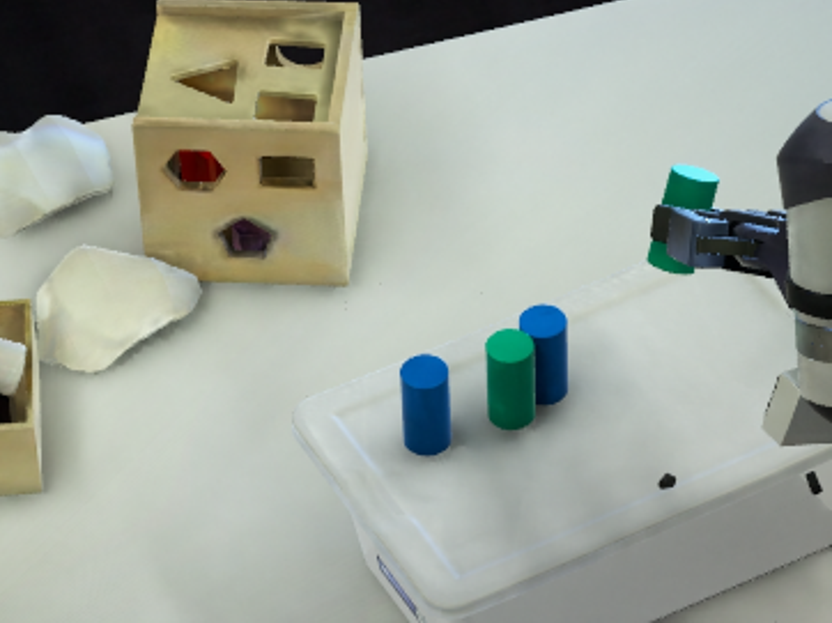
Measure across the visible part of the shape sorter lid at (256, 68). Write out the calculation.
Actual size ≈ 12.6 cm
Endpoints: (147, 65), (335, 71)
Size in the image = √((335 − 147)² + (71 − 65)²) = 188 px
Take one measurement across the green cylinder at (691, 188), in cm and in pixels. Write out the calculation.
Actual size ≈ 2.9 cm
Endpoints: (666, 182), (714, 194)
Size in the image = √((714 − 666)² + (194 − 182)²) = 49 px
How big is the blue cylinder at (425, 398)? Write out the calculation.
Actual size ≈ 6.4 cm
Endpoints: (425, 354), (425, 455)
Size in the image = 455 − 354 = 101 px
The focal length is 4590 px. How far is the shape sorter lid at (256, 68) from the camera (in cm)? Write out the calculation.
Depth = focal length × actual size / size in the image = 4590 × 12.6 / 188 = 307.6 cm
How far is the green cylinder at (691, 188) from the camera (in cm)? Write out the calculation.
Depth = focal length × actual size / size in the image = 4590 × 2.9 / 49 = 271.7 cm
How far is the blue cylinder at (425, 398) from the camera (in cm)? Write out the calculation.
Depth = focal length × actual size / size in the image = 4590 × 6.4 / 101 = 290.9 cm
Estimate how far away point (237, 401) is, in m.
3.024
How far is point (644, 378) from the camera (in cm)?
284.4
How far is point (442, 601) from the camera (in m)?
2.714
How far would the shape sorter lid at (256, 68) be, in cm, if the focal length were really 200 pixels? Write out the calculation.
Depth = focal length × actual size / size in the image = 200 × 12.6 / 188 = 13.4 cm
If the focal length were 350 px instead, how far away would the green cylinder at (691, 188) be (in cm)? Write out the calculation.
Depth = focal length × actual size / size in the image = 350 × 2.9 / 49 = 20.7 cm
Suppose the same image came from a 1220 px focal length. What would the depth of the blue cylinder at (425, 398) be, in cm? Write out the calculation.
Depth = focal length × actual size / size in the image = 1220 × 6.4 / 101 = 77.3 cm
